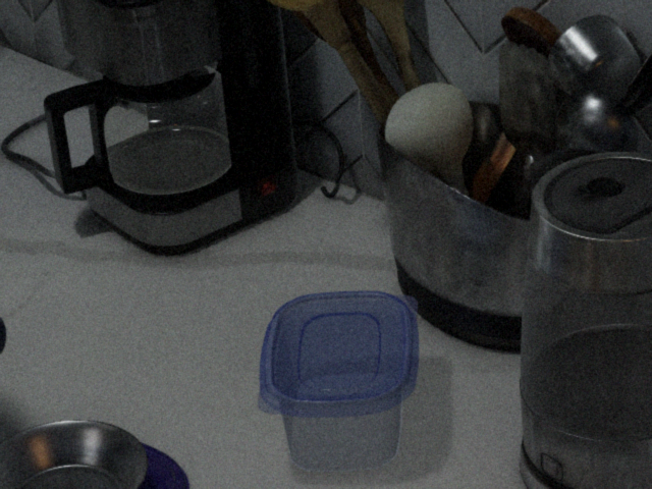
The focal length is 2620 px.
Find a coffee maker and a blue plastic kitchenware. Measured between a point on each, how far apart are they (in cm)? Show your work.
Coffee maker: pixel (161, 51), depth: about 217.7 cm
Blue plastic kitchenware: pixel (369, 362), depth: about 199.9 cm
Difference across the image: about 30.2 cm
Depth difference = 217.7 - 199.9 = 17.8 cm
Distance = sqrt(difference across the image^2 + depth difference^2) = sqrt(30.2^2 + 17.8^2) = 35.1 cm
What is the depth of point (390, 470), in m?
1.999
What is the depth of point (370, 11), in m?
2.231
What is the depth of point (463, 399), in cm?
206.9
